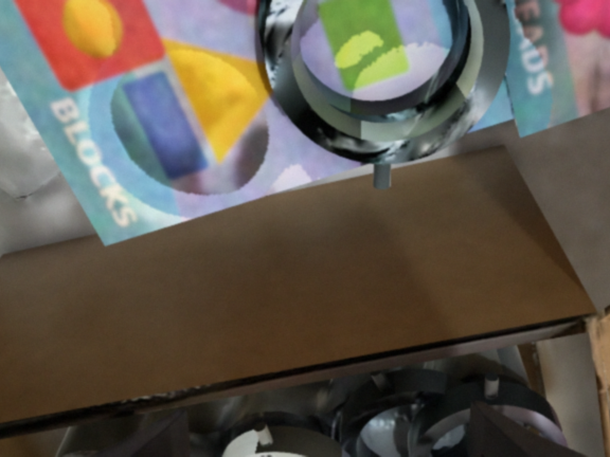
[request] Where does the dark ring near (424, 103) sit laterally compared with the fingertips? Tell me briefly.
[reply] Maybe 1.0 in right.
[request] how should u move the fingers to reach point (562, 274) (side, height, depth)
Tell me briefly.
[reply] I'd say 3.0 in right, 0.8 in up and 2.1 in forward.
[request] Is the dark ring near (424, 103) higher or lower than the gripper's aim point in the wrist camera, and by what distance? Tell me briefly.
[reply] 3.1 in up.
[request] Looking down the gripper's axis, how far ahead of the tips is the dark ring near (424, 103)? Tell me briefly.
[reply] That'd be 1.2 in.
